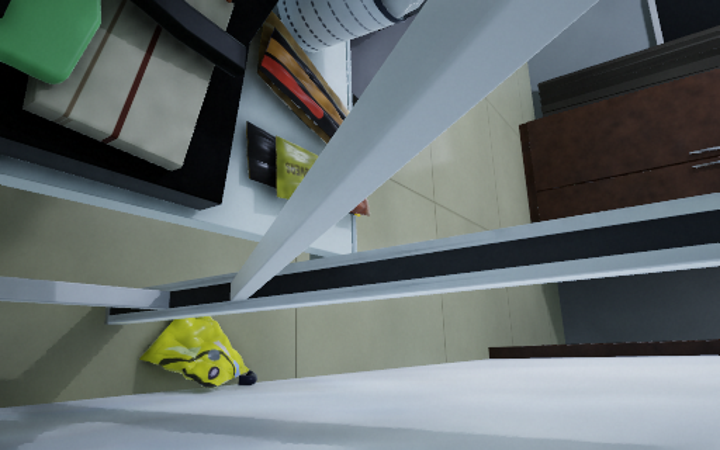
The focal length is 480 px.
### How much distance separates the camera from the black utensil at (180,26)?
30.4 centimeters or so.

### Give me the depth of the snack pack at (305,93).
46.4 centimeters, roughly.

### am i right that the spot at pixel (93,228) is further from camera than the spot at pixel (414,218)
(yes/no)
no

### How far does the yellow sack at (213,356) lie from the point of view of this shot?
The yellow sack at (213,356) sits about 80.5 centimeters away.

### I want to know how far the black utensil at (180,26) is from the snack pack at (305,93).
approx 17.1 centimeters

